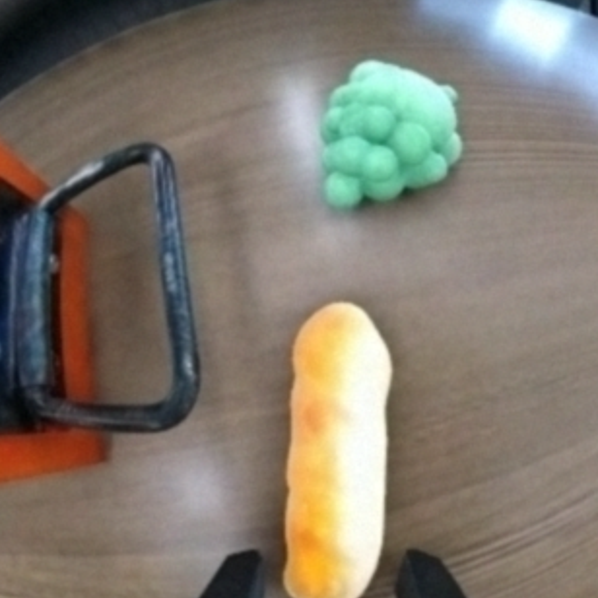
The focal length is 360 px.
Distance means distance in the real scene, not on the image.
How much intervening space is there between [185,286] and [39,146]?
0.619 feet

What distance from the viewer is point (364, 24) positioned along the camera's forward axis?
7.59 inches

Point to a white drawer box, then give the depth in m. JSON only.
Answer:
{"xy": [4, 393], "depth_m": 0.081}

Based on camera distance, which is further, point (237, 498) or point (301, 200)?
point (301, 200)

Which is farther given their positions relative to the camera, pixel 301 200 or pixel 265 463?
pixel 301 200

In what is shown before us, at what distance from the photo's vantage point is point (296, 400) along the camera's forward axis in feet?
0.34

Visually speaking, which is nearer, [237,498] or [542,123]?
[237,498]

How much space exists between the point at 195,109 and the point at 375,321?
0.14 m

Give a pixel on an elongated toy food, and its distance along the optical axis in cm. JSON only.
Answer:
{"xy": [327, 552], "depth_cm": 8.5}

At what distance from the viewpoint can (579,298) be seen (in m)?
0.13

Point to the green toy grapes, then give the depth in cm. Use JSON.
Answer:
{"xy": [414, 127], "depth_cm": 12.0}

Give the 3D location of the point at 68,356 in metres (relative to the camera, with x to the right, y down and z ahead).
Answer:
(-0.090, 0.018, 0.122)

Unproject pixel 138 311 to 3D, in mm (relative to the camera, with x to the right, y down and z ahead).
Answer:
(-66, 3, 141)

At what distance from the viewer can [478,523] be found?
10.5cm

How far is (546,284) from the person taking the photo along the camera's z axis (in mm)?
132

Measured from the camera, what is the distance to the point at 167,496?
0.386 feet

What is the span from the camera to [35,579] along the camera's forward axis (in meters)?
0.11

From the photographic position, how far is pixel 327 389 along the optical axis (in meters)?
0.10

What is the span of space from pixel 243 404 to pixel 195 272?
0.06 meters

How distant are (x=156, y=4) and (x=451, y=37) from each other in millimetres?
315
